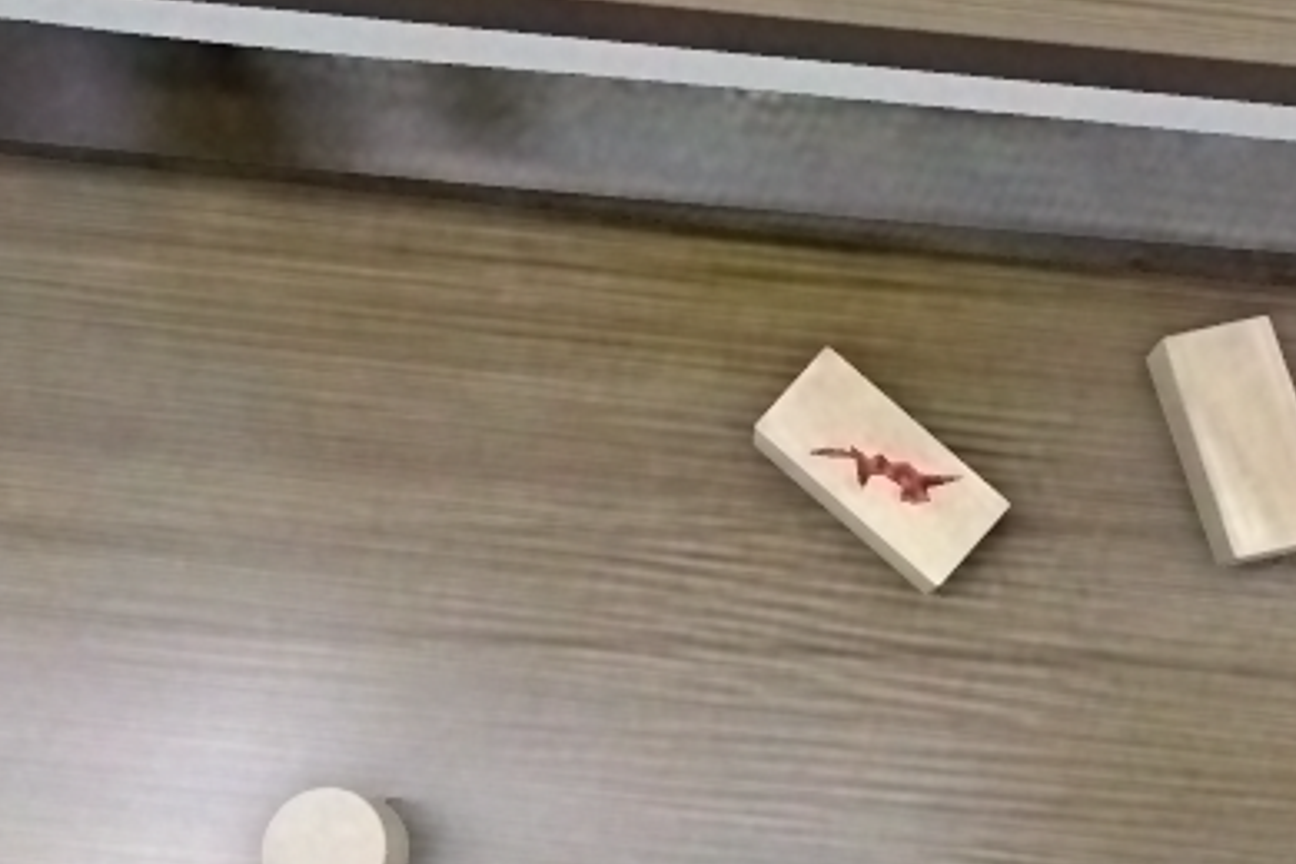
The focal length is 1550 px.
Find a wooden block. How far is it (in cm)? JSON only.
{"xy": [849, 450], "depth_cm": 39.9}
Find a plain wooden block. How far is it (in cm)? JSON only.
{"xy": [1234, 420], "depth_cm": 40.2}
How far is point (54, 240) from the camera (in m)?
0.425
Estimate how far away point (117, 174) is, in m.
0.430
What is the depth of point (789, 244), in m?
0.427
